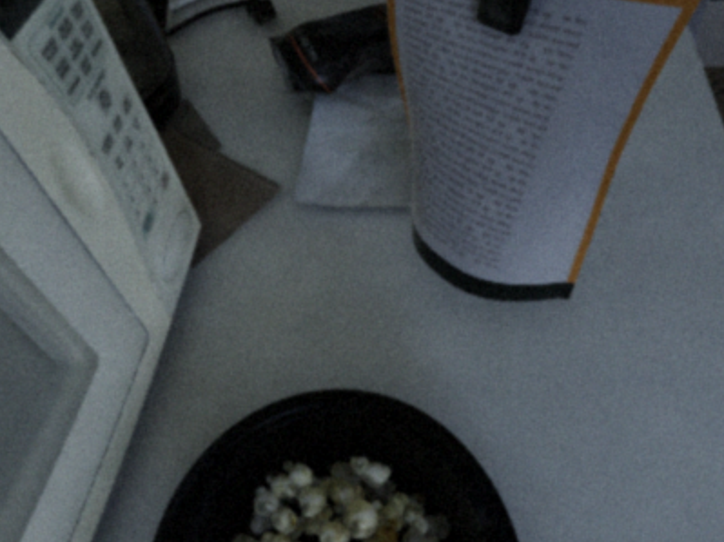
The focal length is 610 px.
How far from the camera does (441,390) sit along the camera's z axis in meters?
0.40

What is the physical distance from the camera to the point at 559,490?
0.35 meters

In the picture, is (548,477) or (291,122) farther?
(291,122)

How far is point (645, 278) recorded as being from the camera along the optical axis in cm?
43.1

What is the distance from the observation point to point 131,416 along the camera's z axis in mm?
382

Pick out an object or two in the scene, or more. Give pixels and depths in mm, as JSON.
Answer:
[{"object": "snack bag", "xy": [325, 60], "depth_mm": 532}]

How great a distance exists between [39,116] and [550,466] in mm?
336

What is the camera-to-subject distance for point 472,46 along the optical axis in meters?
0.30

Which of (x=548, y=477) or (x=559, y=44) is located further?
(x=548, y=477)

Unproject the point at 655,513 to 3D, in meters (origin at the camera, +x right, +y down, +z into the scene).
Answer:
(0.152, 0.127, 0.342)

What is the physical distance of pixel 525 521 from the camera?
34.6 cm

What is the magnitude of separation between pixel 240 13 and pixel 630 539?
26.87 inches

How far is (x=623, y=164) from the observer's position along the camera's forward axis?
1.631 feet

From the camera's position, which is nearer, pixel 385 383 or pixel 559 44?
pixel 559 44

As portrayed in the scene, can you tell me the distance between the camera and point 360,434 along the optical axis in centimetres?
34.9

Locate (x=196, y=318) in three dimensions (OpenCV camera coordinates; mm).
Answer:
(-129, 35, 457)

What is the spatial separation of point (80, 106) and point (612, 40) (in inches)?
10.61

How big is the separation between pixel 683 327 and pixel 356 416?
0.22 metres
